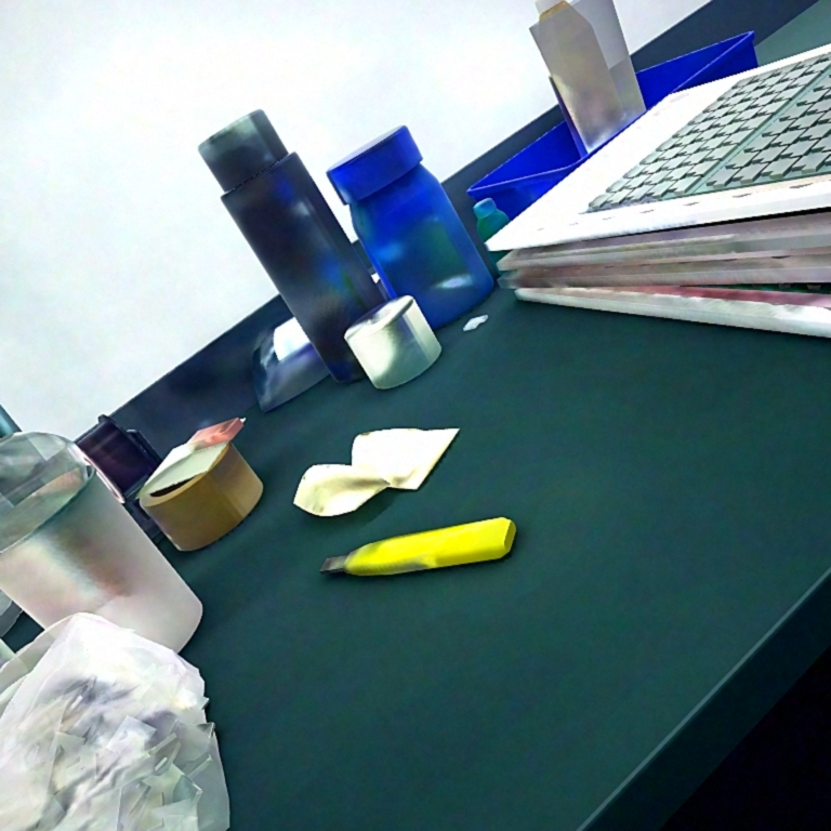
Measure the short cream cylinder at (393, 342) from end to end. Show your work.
Actual size ≈ 7.1 cm
Edge pixels: (360, 363), (427, 323)
Apparent size = √((427 − 360)² + (363 − 323)²) = 78 px
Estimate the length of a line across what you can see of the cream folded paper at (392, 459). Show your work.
Actual size ≈ 12.1 cm
Edge pixels: (296, 493), (453, 439)
Apparent size = √((453 − 296)² + (493 − 439)²) = 166 px
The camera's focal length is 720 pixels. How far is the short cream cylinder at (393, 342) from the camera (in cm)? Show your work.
Depth = focal length × actual size / apparent size = 720 × 7.1 / 78 = 65.5 cm
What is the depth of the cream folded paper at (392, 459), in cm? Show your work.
Depth = focal length × actual size / apparent size = 720 × 12.1 / 166 = 52.5 cm
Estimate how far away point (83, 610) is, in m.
0.425
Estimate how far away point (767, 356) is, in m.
0.403
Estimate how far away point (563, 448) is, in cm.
43.1
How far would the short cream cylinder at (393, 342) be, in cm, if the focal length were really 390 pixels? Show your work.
Depth = focal length × actual size / apparent size = 390 × 7.1 / 78 = 35.5 cm
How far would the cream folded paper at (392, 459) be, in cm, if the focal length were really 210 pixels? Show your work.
Depth = focal length × actual size / apparent size = 210 × 12.1 / 166 = 15.3 cm
